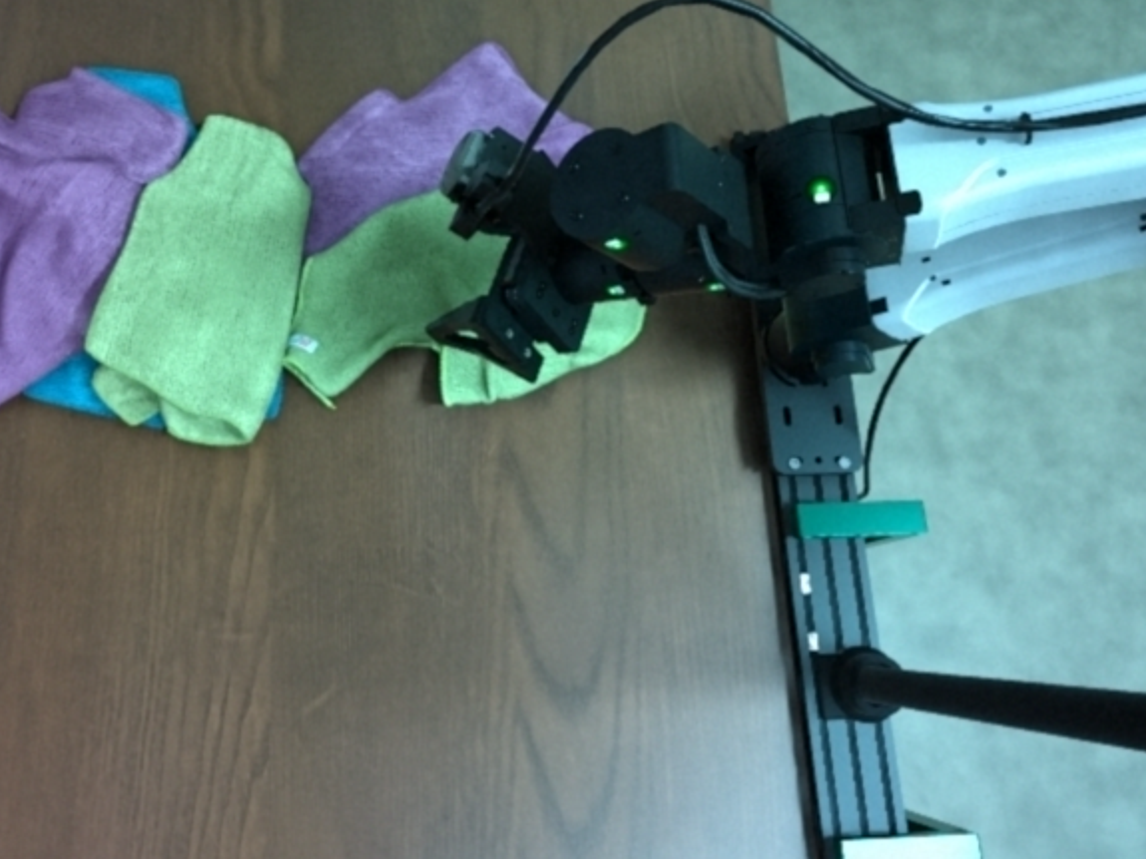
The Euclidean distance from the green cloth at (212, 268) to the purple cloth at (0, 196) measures 18.6 cm.
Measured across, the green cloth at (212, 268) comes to 13.4 cm.
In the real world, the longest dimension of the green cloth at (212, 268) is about 25.7 cm.
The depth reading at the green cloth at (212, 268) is 72.8 cm.
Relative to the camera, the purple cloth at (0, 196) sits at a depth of 75.0 cm.
